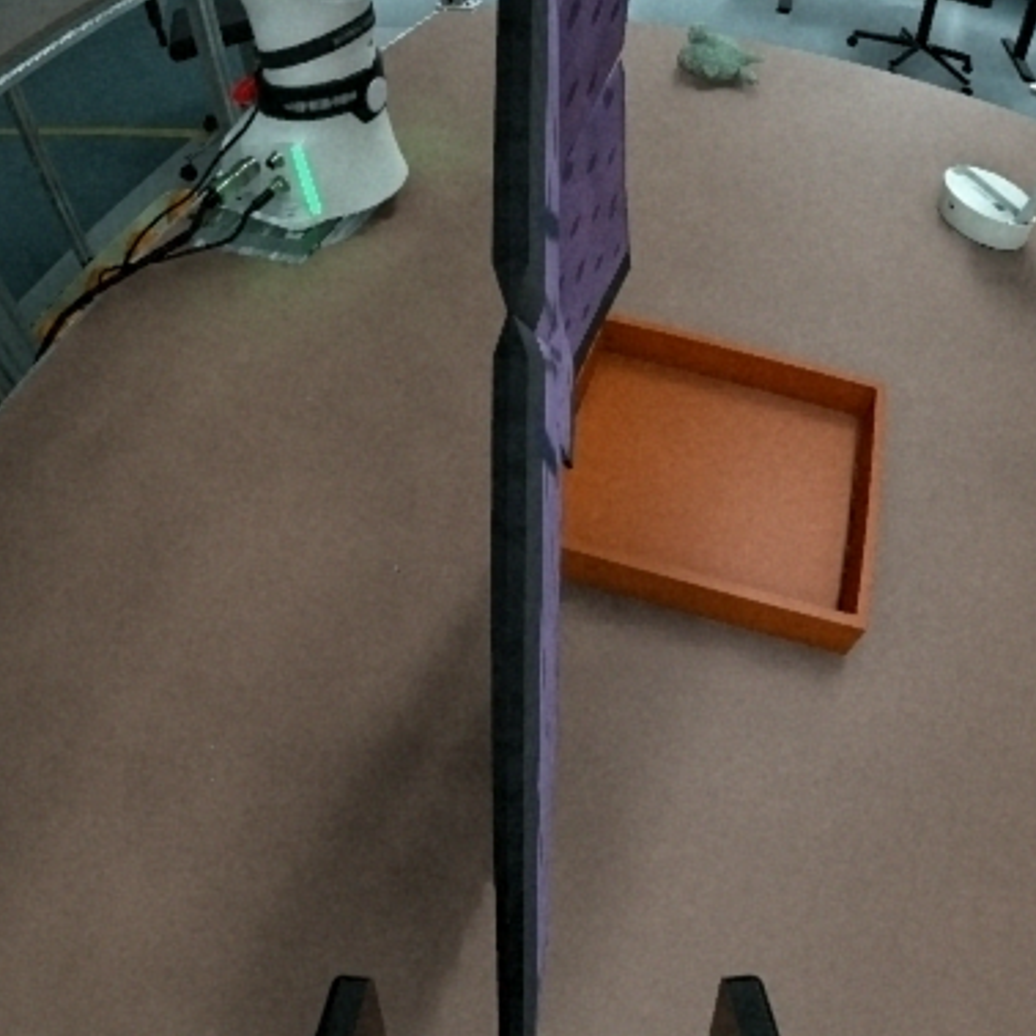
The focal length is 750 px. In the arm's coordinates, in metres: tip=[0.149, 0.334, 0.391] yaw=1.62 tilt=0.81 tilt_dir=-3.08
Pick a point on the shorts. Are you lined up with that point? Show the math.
Shorts: at (574, 47)
Where the gripper would land if lowered straight down: (553, 965)
Gap right in the image ≈ 0.008 m
Gap up in the image ≈ 0.203 m
Image right, in the arm's axes = (cos(yaw), sin(yaw)) = (cos(1.62), sin(1.62)) = (-0.049, 0.999)
Image up, in the arm's axes = (-sin(yaw), cos(yaw)) = (-0.999, -0.049)
Move = gap right × image right + gap up × image up = 0.008 × (-0.049, 0.999) + 0.203 × (-0.999, -0.049) = (-0.203, -0.002) m
Target = tip + move = (0.149, 0.334) + (-0.203, -0.002) = (-0.054, 0.332) m
Distance to move = √((-0.203)² + (-0.002)²) = 0.203 m
Lined up (within 0.02 m)? 0.203 ≥ 0.02, so no
